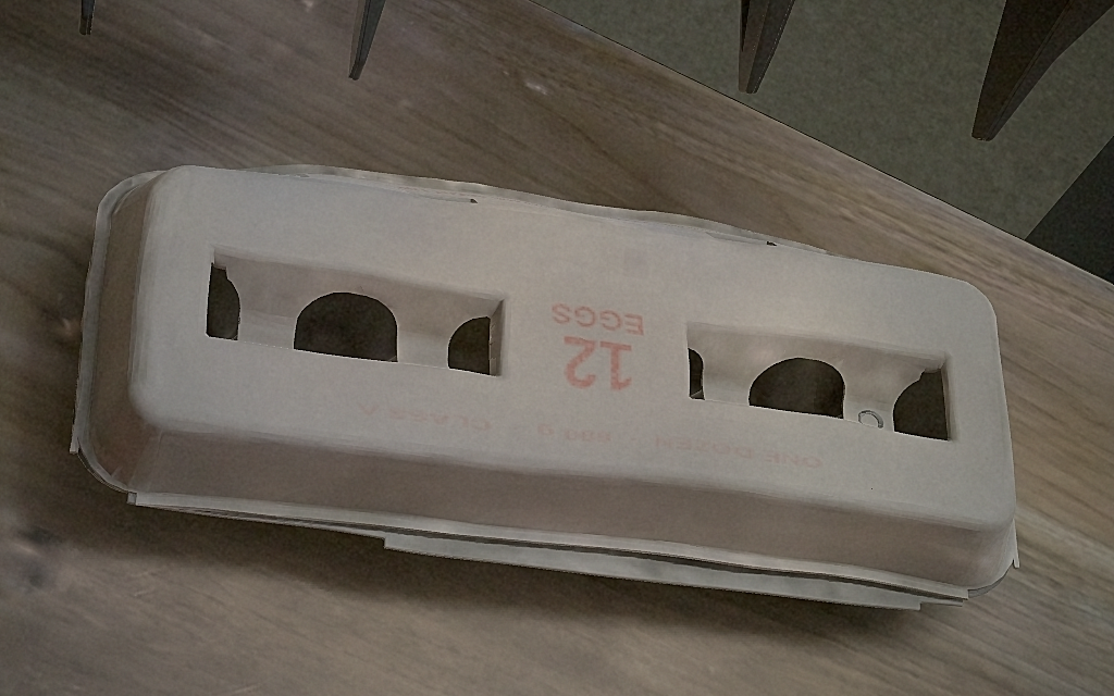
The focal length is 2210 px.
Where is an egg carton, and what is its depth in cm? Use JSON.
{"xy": [420, 425], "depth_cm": 63.5}
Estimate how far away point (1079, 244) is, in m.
1.25
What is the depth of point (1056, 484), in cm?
77.1
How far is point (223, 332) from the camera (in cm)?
70.3
